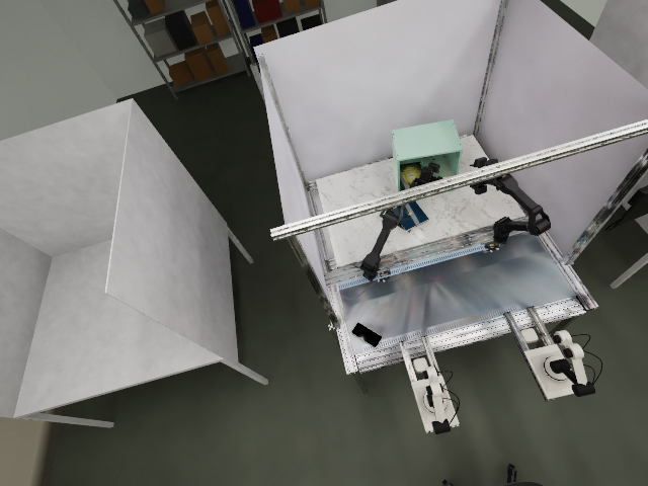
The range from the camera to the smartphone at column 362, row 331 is 183 cm.
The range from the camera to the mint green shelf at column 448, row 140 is 194 cm.
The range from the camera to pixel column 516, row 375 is 228 cm.
